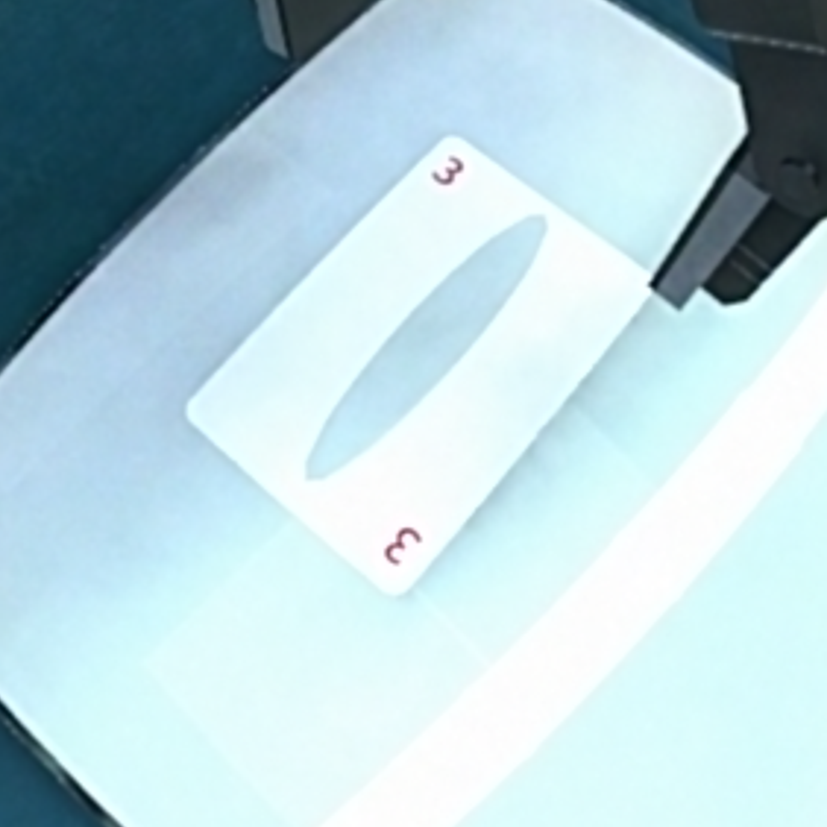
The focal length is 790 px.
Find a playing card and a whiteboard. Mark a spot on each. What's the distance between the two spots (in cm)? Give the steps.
Playing card: pixel (385, 511), depth ≈ 15.0 cm
Whiteboard: pixel (822, 629), depth ≈ 13.7 cm
Gap across the image ≈ 9.4 cm
Depth gap = 15.0 - 13.7 = 1.3 cm
Total distance = √(gap across the image² + depth gap²) = √(9.4² + 1.3²) = 9.5 cm
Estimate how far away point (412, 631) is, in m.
0.146
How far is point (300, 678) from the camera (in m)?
0.146
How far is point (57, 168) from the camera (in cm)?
18.1
